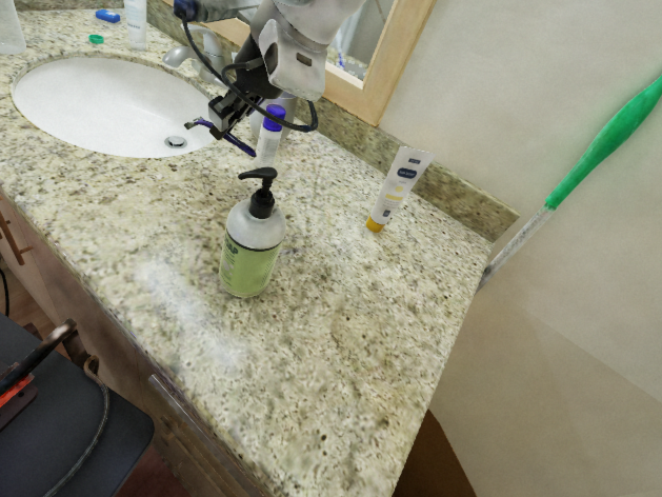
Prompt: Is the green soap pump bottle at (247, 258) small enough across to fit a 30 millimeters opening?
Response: no

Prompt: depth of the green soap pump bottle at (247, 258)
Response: 373 millimeters

